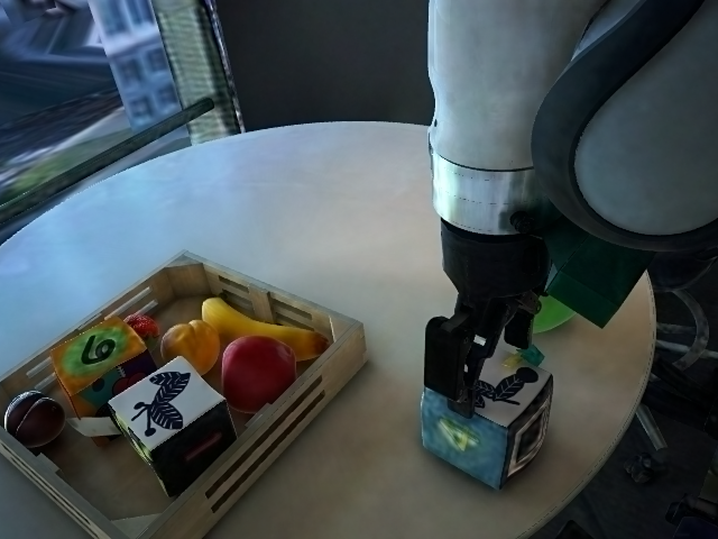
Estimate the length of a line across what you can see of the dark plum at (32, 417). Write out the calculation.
Real size ≈ 5.5 cm
Edge pixels: (13, 400), (55, 437)
Size in the image = √((55 - 13)² + (437 - 400)²) = 56 px
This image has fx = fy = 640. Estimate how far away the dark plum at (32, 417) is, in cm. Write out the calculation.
Distance from the camera = focal length · real size / size in the image = 640 · 5.5 / 56 = 62.9 cm
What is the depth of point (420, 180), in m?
0.975
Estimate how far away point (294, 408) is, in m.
0.600
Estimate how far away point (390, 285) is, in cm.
78.1
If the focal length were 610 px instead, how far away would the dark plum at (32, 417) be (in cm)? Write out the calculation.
Distance from the camera = focal length · real size / size in the image = 610 · 5.5 / 56 = 59.9 cm
